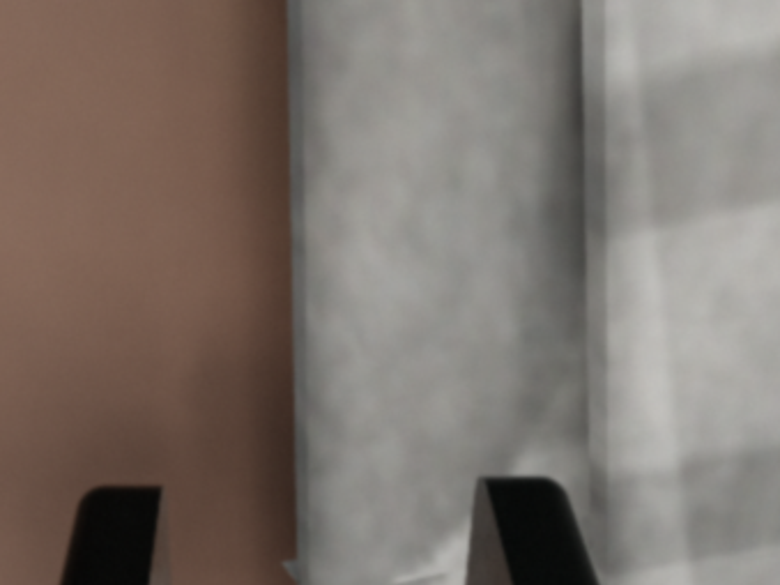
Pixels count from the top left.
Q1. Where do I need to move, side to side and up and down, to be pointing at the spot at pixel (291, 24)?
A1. 0.2 centimeters left and 3.8 centimeters up.

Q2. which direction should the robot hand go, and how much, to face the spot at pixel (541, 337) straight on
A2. 2.1 centimeters right and 0.9 centimeters up.

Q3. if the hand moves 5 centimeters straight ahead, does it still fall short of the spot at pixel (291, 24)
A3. No.

